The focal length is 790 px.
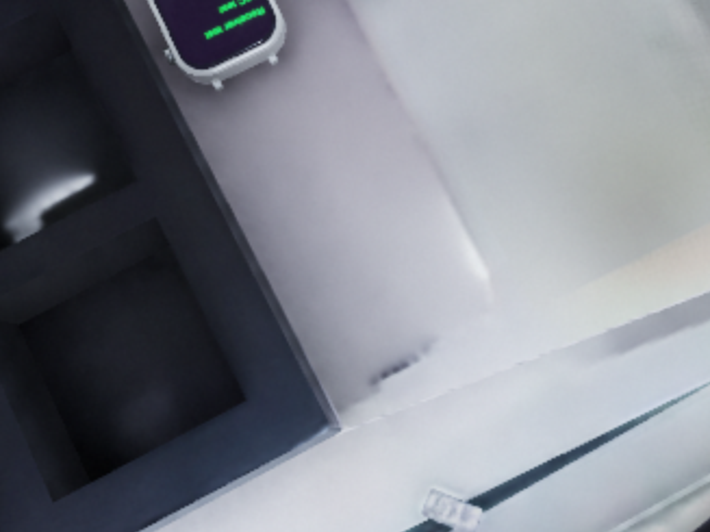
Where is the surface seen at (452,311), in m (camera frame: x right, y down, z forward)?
(0.031, 0.014, 0.244)

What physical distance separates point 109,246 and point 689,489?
0.189 meters

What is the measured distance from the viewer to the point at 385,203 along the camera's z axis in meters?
0.253

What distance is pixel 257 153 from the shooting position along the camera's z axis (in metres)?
0.261

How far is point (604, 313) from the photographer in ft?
0.783

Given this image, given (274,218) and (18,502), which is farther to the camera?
(274,218)

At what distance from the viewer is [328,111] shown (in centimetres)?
26.2

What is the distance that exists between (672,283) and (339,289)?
104mm

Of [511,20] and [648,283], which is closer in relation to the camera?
[648,283]

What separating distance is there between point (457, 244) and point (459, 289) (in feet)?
0.048

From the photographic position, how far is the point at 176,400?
24.1 cm

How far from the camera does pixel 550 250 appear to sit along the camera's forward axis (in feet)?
0.803

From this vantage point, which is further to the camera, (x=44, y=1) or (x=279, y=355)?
(x=44, y=1)

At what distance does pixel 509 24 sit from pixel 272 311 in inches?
4.95

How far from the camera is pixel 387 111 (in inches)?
10.24

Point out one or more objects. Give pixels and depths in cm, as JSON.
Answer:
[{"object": "small rectangular block", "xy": [444, 502], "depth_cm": 24.3}, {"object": "watch", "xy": [213, 33], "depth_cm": 25.8}]

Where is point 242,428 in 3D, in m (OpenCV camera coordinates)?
(-0.030, 0.044, 0.211)

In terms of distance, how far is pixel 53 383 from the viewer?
0.806 ft
